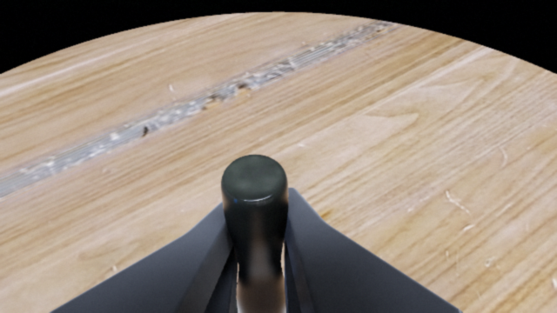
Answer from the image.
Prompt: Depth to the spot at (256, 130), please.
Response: Roughly 0.354 metres.

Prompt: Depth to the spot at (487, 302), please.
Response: Roughly 0.266 metres.

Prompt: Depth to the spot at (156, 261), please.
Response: Roughly 0.086 metres.

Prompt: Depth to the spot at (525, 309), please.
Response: Roughly 0.263 metres.

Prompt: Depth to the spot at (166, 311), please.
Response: Roughly 0.067 metres.

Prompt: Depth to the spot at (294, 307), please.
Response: Roughly 0.115 metres.

